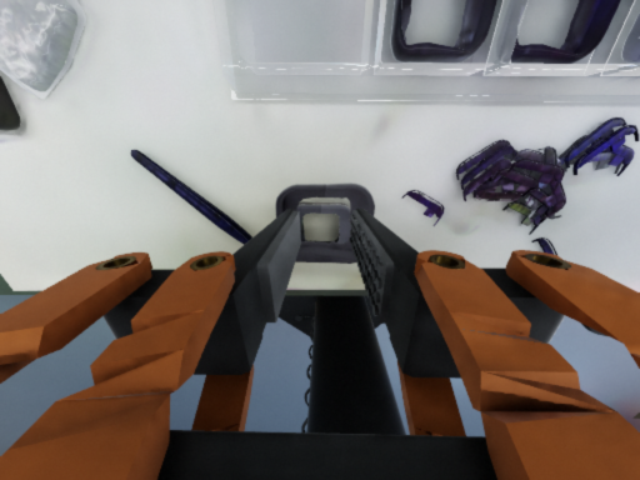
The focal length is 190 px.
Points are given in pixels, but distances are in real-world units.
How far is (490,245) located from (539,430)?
0.698 ft

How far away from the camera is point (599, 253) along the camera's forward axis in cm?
17.2

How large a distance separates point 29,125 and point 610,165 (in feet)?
1.484

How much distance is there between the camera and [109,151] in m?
0.150

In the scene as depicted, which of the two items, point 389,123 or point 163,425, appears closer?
point 163,425

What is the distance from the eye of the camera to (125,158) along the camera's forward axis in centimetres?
15.2

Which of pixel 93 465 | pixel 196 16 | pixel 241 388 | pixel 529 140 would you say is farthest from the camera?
pixel 529 140

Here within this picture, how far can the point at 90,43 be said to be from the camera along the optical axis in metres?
0.125

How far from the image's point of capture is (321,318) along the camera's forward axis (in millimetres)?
459

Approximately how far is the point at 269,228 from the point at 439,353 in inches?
2.50

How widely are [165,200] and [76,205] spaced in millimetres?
83

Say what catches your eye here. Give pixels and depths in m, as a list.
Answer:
- clip (501,163): 0.139 m
- dark tweezers (211,213): 0.158 m

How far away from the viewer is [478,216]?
0.162 m

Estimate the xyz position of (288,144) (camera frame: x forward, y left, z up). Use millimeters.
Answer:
(145, 25, 74)

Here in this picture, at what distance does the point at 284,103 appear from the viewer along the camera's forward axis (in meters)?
0.135

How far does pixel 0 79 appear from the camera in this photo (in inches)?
5.17

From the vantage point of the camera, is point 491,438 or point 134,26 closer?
point 491,438

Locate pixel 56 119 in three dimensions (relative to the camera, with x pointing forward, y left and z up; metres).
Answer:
(0.143, 0.201, 0.092)
